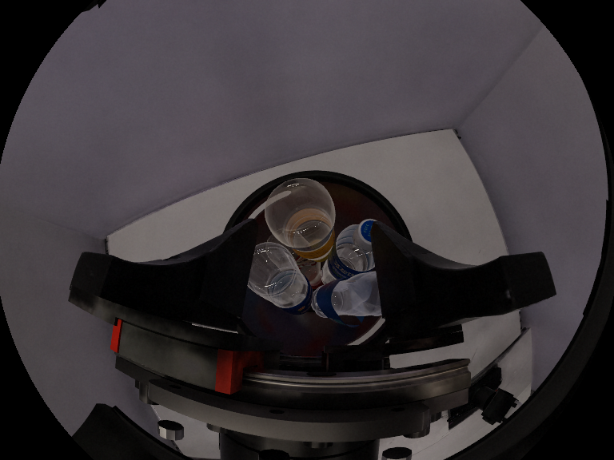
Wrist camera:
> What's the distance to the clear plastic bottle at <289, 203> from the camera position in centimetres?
20.3 cm
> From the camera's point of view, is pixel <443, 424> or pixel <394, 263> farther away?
pixel <443, 424>
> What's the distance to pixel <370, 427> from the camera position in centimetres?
2.1 cm
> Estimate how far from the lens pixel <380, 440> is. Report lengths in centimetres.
33.1 cm
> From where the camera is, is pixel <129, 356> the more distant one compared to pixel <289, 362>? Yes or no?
no
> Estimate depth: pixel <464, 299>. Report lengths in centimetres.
4.7 cm
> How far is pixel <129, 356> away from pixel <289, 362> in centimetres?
8.6 cm
